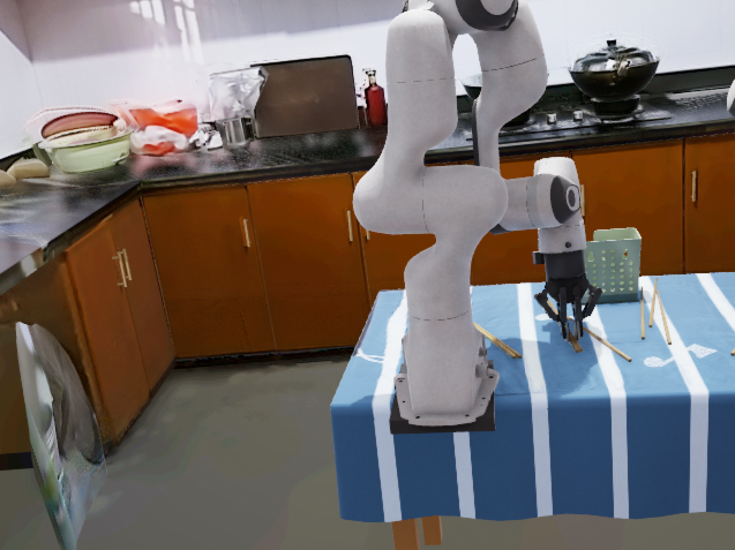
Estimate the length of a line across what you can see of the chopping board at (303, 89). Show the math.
True size ~ 31.9 cm
Edge pixels: (300, 57), (308, 134)
Size in the image = sqrt((308 - 300)**2 + (134 - 57)**2) = 77 px
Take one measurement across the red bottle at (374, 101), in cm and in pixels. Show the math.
True size ~ 23.4 cm
Edge pixels: (370, 69), (378, 126)
Size in the image = sqrt((378 - 370)**2 + (126 - 69)**2) = 58 px
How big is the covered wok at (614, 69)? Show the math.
True size ~ 25.5 cm
Edge pixels: (588, 95), (639, 45)
Size in the image = sqrt((639 - 588)**2 + (95 - 45)**2) = 71 px
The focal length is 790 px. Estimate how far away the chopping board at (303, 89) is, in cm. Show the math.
Distance from the camera = focal length * true size / size in the image = 790 * 31.9 / 77 = 327.3 cm
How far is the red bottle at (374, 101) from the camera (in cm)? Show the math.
Distance from the camera = focal length * true size / size in the image = 790 * 23.4 / 58 = 318.7 cm
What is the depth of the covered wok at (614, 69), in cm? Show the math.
Distance from the camera = focal length * true size / size in the image = 790 * 25.5 / 71 = 283.7 cm
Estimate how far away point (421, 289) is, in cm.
130.1
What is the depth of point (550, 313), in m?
1.509
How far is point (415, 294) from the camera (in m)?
1.312
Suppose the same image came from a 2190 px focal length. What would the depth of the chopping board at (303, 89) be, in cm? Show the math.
Distance from the camera = focal length * true size / size in the image = 2190 * 31.9 / 77 = 907.3 cm
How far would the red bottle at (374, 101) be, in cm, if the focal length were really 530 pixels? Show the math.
Distance from the camera = focal length * true size / size in the image = 530 * 23.4 / 58 = 213.8 cm
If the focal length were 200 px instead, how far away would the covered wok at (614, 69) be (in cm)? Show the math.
Distance from the camera = focal length * true size / size in the image = 200 * 25.5 / 71 = 71.8 cm
